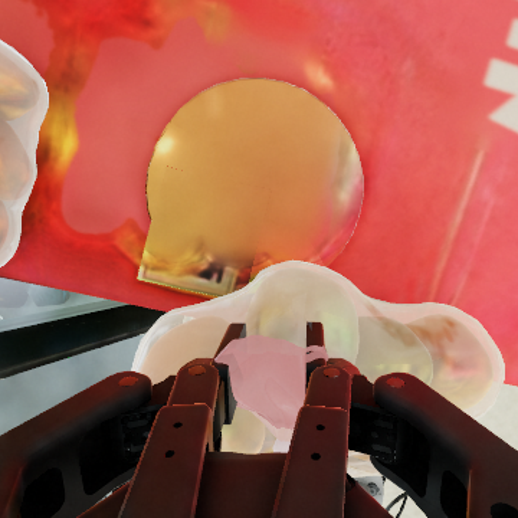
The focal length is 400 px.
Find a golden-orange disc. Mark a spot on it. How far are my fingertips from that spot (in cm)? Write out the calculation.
Where the fingertips would meet: at (276, 345), depth ≈ 16.5 cm
Golden-orange disc: at (230, 196), depth ≈ 29.4 cm
Ahead = object depth - fingertip depth = 29.4 - 16.5 = 12.9 cm
Right of the fingertips ≈ -4.4 cm
Down from the fingertips ≈ -8.2 cm
Straight-line distance = sqrt(ahead^2 + right^2 + down^2) = sqrt(12.9^2 + (-4.4)^2 + (-8.2)^2) = 15.9 cm
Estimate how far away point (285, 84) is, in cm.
28.2
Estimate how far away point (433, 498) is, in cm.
9.7
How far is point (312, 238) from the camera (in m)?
0.306
